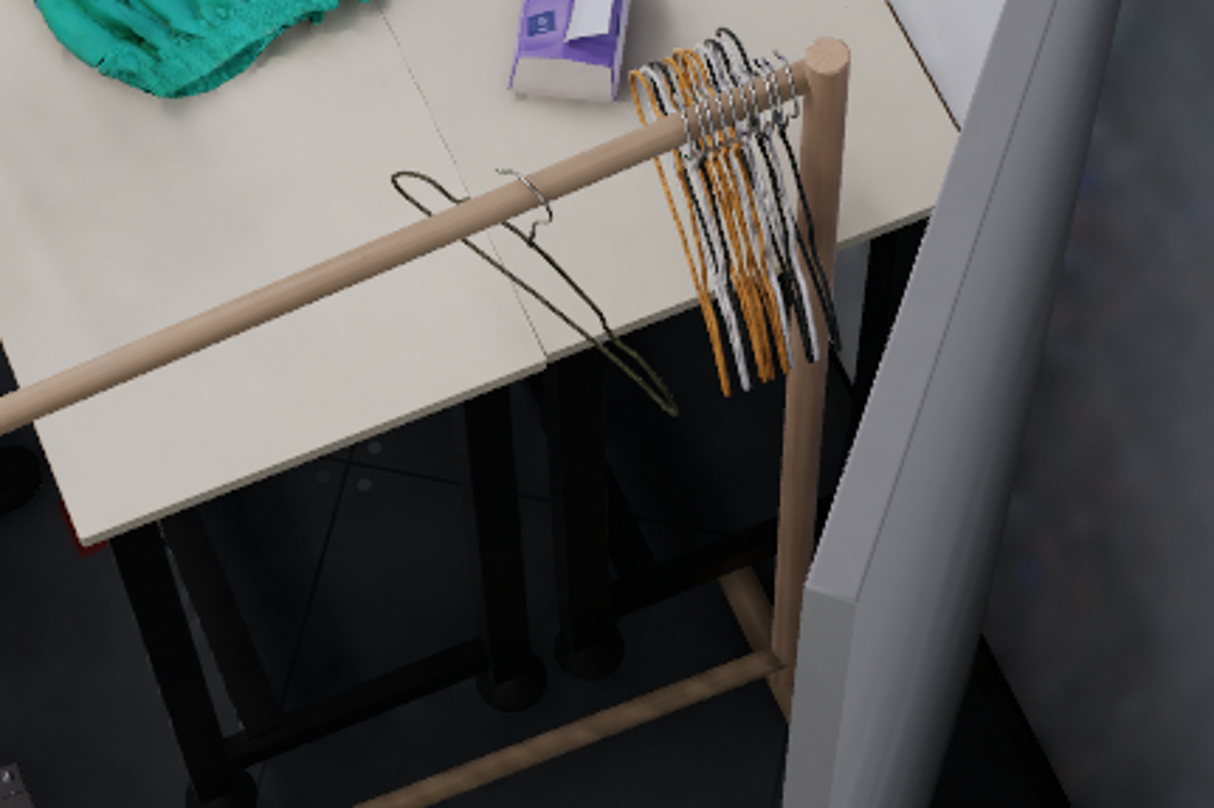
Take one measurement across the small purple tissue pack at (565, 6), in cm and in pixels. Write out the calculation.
Physical size ≈ 8.9 cm
Endpoints: (521, 0), (627, 15)
Size in pixels = sqrt((627 - 521)^2 + (15 - 0)^2) = 107 px
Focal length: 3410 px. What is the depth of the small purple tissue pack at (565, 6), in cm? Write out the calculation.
Distance from the camera = focal length * physical size / size in pixels = 3410 * 8.9 / 107 = 283.6 cm
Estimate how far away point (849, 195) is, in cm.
281.7
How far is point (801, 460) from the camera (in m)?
2.988
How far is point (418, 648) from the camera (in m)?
3.468
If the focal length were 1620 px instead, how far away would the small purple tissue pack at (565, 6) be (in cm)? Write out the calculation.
Distance from the camera = focal length * physical size / size in pixels = 1620 * 8.9 / 107 = 134.7 cm
